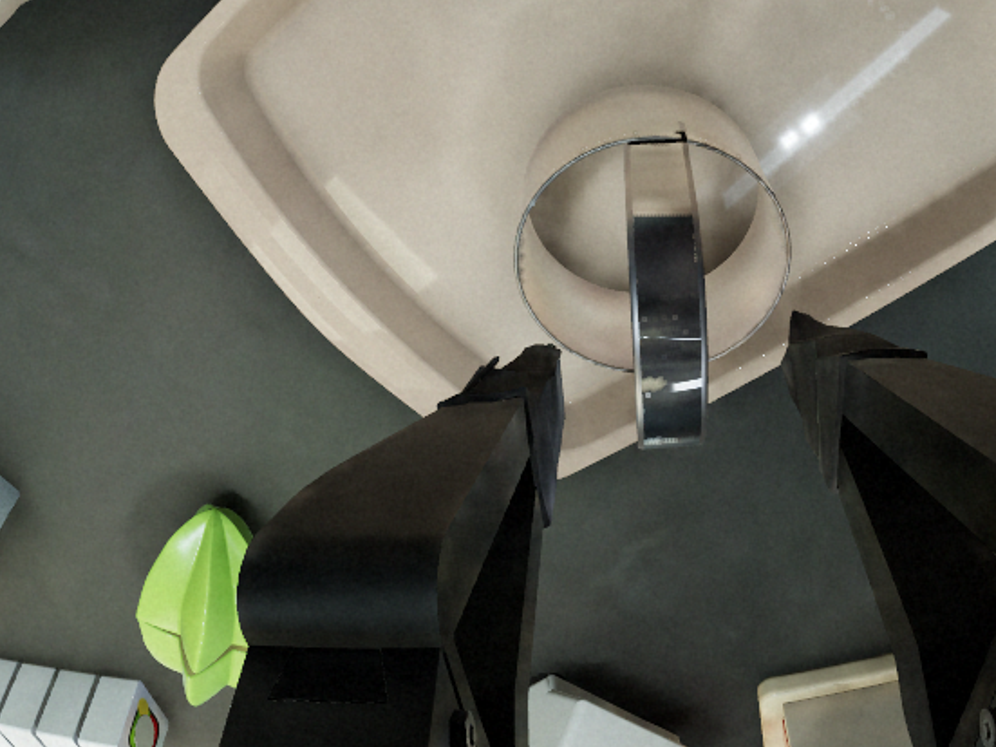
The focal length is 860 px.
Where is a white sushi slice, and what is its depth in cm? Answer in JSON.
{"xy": [55, 722], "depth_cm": 28.8}
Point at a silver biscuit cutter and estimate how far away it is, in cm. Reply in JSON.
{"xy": [666, 230], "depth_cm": 13.7}
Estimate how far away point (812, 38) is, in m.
0.179
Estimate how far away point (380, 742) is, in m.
0.063
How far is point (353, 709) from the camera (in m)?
0.066
